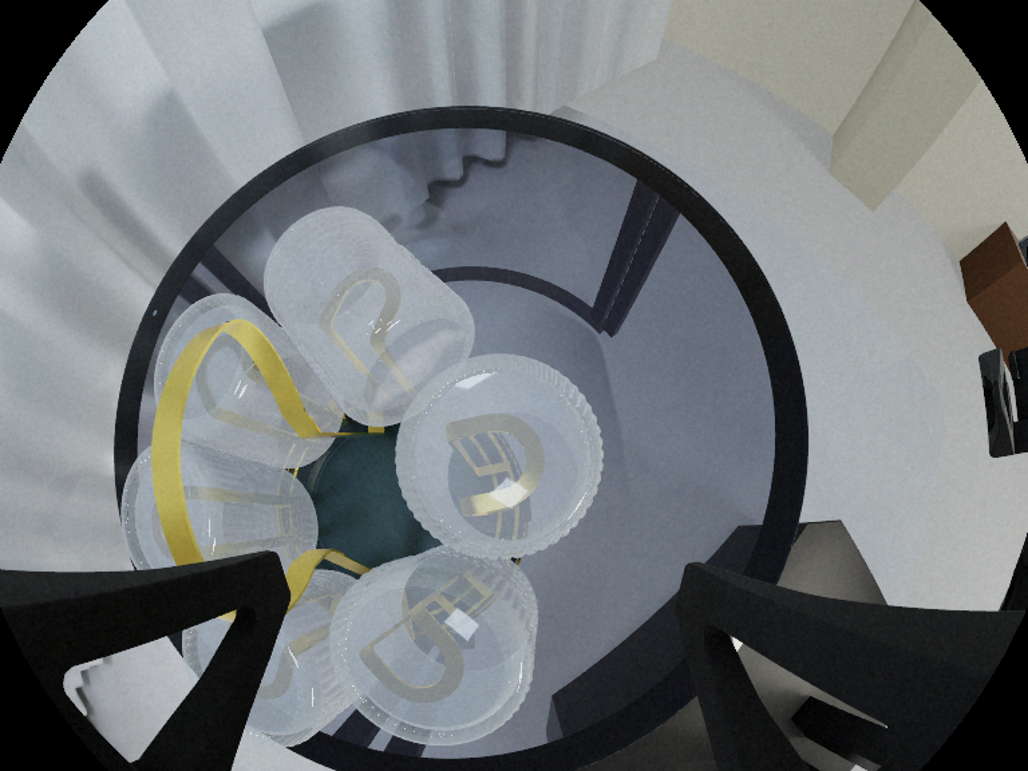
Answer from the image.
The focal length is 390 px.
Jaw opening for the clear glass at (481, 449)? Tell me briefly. About 0.068 m across.
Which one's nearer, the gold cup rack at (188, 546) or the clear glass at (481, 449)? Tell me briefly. Going with the gold cup rack.
